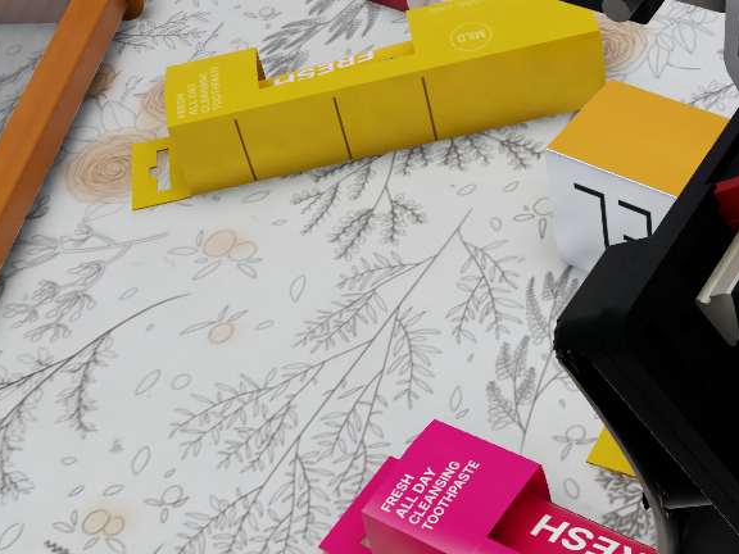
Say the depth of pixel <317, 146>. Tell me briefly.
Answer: Depth: 22.3 inches.
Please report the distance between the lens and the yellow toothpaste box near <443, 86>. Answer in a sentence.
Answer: The camera is 21.8 inches from the yellow toothpaste box near <443, 86>.
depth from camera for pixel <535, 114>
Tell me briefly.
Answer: Roughly 22.4 inches.
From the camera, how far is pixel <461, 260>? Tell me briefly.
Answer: Maybe 20.9 inches.
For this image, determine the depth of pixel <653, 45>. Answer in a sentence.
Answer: It's roughly 23.1 inches from the lens.
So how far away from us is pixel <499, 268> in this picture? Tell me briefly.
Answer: 20.6 inches.
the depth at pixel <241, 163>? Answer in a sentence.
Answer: The camera is 22.4 inches from pixel <241, 163>.
